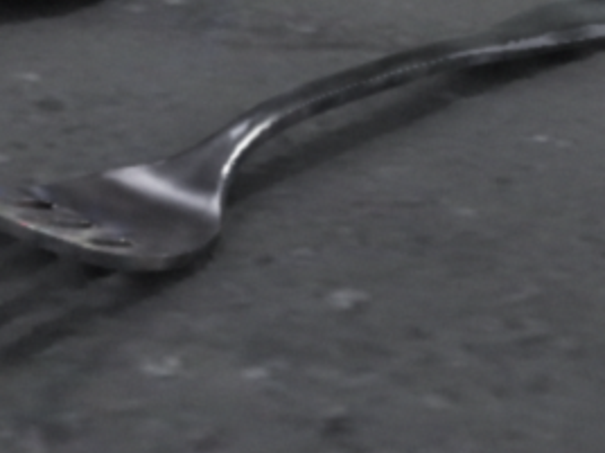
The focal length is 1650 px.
1. Need depth of point [500, 276] from the camera.
21.1 cm
2. The polished fork at [147, 203] is how far from the camera?
21.1 cm
3. What is the depth value of point [579, 363]?
19.4 cm
